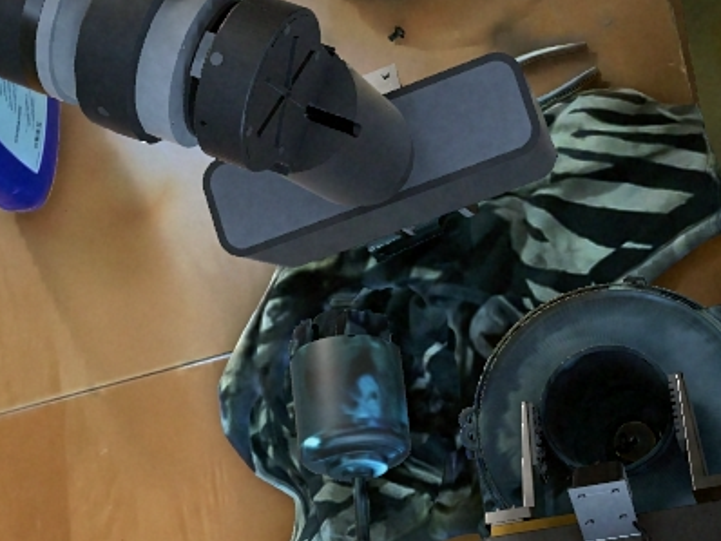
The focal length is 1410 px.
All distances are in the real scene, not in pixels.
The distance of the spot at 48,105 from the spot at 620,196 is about four hundred twenty-nine millimetres.
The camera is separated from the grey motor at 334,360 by eight hundred sixteen millimetres.
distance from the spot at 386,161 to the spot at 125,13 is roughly one hundred thirty-eight millimetres
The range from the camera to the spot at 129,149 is one thousand twenty-eight millimetres.
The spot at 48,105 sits one thousand thirty-six millimetres from the camera.
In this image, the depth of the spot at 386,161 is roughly five hundred forty-eight millimetres.
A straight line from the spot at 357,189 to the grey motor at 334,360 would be two hundred eighty-one millimetres long.
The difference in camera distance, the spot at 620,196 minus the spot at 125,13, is four hundred twenty-six millimetres.
